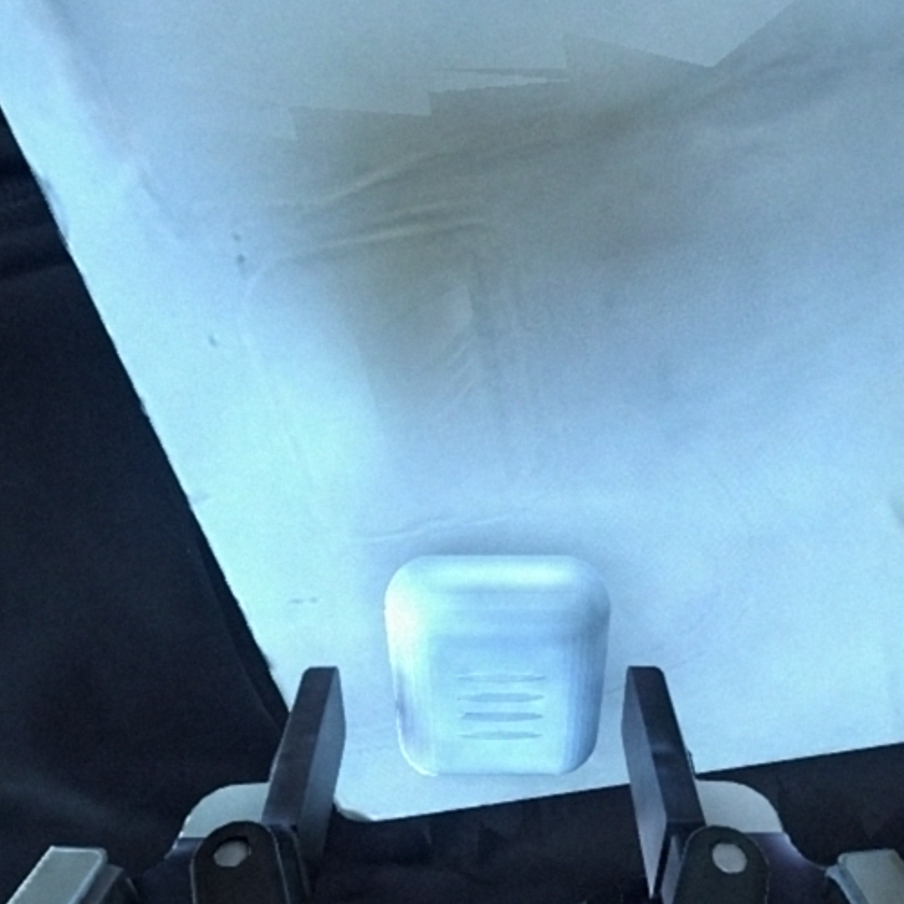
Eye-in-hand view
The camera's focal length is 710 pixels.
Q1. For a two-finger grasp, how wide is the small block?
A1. The real width of the small block is roughly 4.1cm.

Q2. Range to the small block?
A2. The distance from the camera to the small block is 13.6cm.

